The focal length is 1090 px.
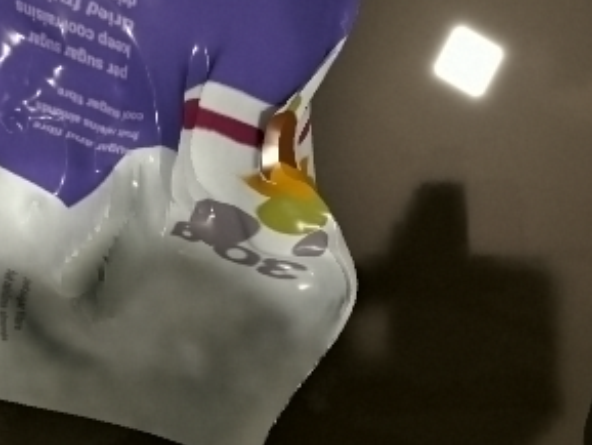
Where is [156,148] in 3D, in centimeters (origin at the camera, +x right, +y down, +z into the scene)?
(-2.1, -1.1, 16.3)

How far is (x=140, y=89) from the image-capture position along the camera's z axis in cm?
15.9

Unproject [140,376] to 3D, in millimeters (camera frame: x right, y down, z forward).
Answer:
(-26, 26, 184)

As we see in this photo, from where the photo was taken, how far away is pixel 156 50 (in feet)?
0.52

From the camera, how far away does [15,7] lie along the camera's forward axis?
0.15 metres

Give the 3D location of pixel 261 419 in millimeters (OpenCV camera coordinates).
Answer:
(-5, 29, 160)

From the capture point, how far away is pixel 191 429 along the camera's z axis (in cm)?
18.0

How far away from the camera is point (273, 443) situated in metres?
0.20

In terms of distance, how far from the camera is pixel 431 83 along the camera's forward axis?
18.3 cm

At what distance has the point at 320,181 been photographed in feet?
0.61

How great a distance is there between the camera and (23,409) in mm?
193

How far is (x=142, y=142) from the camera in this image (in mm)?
161
